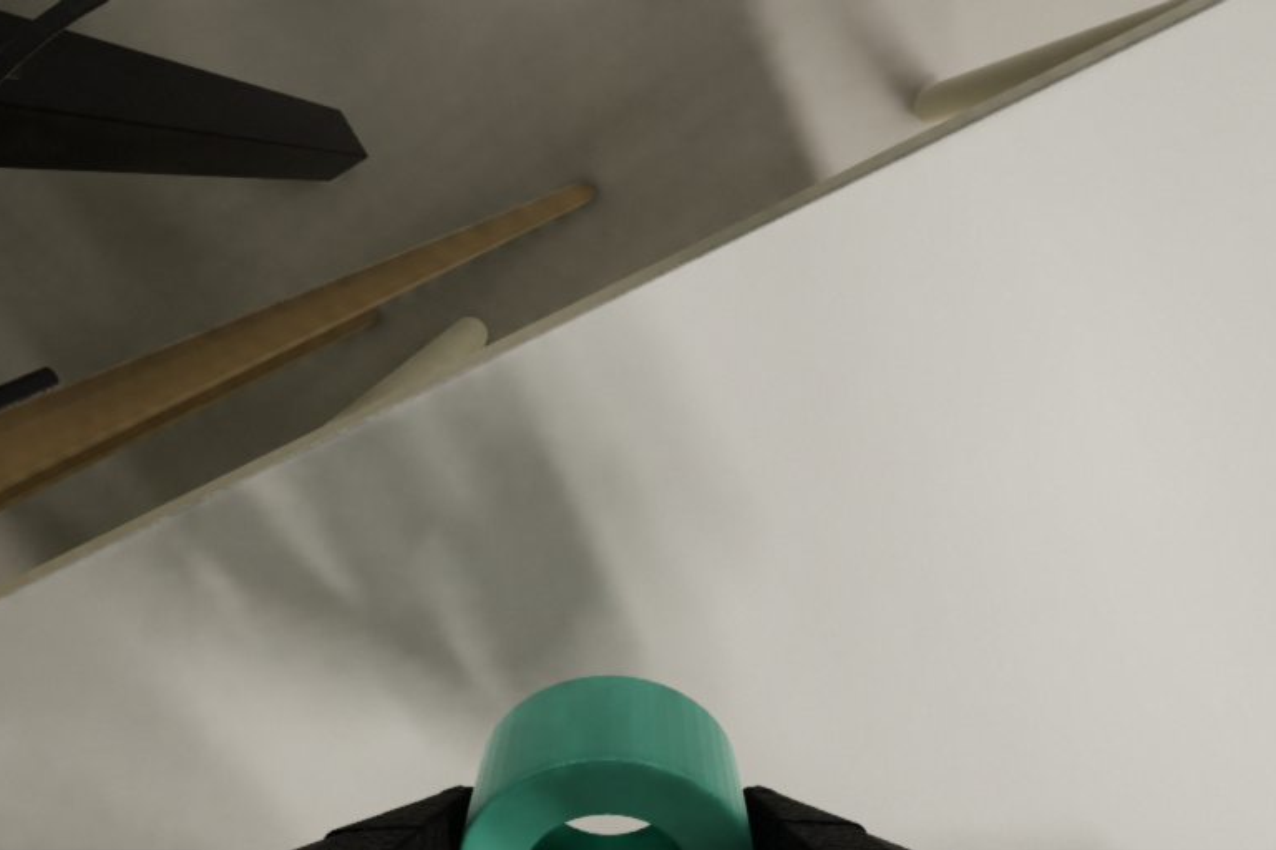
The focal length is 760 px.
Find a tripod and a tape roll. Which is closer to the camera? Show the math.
Tripod: pixel (4, 470), depth: about 21.8 cm
Tape roll: pixel (644, 731), depth: about 10.7 cm
Compare the depths: 10.7 < 21.8
Closer to the camera: tape roll
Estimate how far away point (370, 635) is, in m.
0.153
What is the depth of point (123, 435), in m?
0.403
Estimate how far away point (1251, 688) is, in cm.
15.9
